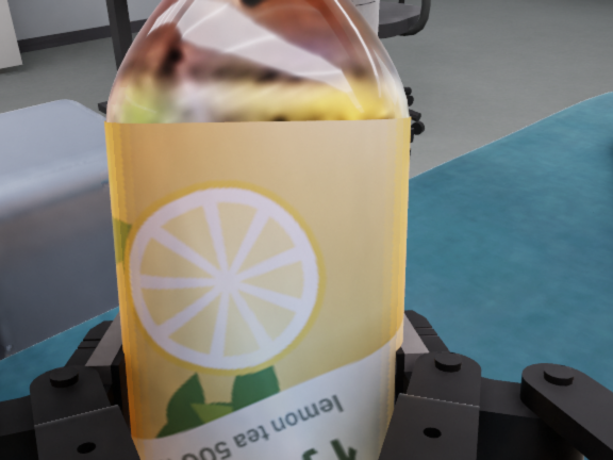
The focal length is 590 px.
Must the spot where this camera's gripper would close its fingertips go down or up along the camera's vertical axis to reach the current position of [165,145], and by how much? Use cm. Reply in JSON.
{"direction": "up", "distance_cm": 4.2}

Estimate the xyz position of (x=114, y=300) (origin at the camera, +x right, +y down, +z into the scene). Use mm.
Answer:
(-195, 72, 589)

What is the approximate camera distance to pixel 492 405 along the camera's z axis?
4.25 inches

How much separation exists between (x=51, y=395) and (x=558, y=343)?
12.97 inches

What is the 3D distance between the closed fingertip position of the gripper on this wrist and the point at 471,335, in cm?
24.7

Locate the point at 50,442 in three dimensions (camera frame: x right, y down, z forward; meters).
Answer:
(-0.035, 0.029, 0.080)

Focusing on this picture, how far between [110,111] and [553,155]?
572 mm

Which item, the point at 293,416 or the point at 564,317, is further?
the point at 564,317

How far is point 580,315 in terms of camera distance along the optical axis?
0.385m

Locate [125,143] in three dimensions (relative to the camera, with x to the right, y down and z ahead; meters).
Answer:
(-0.032, -0.015, 0.103)

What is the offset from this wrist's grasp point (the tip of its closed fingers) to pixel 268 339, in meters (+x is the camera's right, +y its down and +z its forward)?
(0.005, -0.007, -0.040)

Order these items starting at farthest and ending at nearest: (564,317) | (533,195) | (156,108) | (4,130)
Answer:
(4,130)
(533,195)
(564,317)
(156,108)

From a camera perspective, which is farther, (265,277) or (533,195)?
(533,195)

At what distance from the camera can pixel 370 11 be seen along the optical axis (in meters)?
0.526

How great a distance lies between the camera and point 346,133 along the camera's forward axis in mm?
104

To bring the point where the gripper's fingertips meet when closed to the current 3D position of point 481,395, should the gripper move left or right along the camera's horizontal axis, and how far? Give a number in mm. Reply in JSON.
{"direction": "right", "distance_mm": 45}

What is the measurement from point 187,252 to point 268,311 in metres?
0.019

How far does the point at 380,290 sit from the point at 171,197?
0.043 m

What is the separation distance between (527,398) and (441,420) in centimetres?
2.9

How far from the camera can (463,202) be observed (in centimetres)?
51.5

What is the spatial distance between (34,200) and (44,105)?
19.4 cm

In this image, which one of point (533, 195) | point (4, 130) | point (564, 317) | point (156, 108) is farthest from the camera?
point (4, 130)

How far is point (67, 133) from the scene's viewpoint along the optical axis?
0.570m

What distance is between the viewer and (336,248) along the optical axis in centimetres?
10.8

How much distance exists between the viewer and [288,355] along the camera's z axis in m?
0.113

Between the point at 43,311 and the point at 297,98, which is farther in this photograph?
the point at 43,311

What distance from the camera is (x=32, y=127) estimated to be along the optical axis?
0.585 metres
